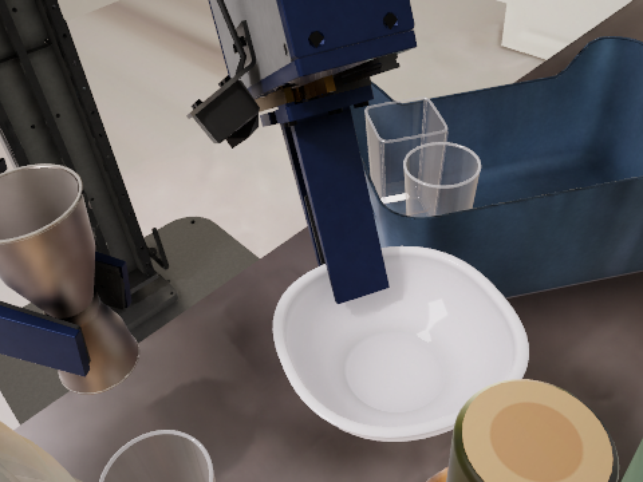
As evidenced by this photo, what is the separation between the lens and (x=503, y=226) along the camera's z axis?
14.43 inches

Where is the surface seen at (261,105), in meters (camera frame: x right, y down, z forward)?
(-0.029, -0.067, 0.305)

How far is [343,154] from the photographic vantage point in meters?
0.28

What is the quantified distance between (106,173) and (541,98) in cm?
71.5

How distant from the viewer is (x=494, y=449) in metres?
0.12

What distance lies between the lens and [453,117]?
1.634ft

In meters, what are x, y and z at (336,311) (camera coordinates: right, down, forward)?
(0.007, 0.034, 0.301)

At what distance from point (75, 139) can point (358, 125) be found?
24.82 inches

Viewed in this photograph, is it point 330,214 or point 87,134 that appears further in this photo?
point 87,134

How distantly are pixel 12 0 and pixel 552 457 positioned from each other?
0.89 metres

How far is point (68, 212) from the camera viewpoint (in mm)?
200

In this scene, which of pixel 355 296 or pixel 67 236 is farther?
pixel 355 296

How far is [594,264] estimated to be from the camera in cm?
41.8

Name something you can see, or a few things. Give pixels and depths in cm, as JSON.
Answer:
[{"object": "steel jigger", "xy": [31, 214], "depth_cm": 23.1}]

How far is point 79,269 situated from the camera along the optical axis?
0.22 m

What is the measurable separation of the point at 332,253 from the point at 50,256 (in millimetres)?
127

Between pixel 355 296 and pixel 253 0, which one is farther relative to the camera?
pixel 355 296

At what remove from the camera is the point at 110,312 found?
25.2cm
